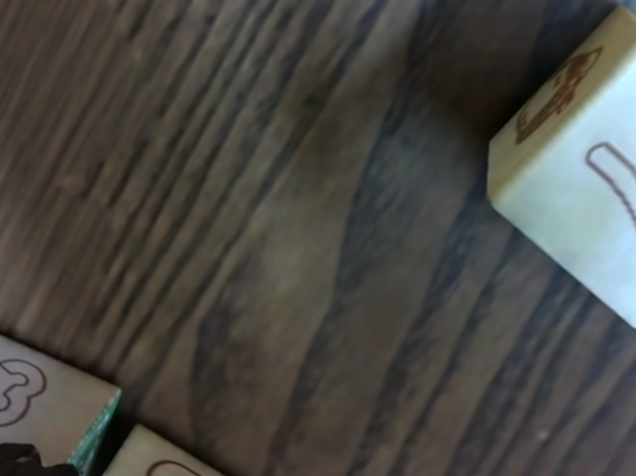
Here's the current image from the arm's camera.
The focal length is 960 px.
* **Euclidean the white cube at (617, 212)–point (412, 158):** 1.7 in
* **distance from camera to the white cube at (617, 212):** 5.0 in
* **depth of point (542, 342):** 6.6 in
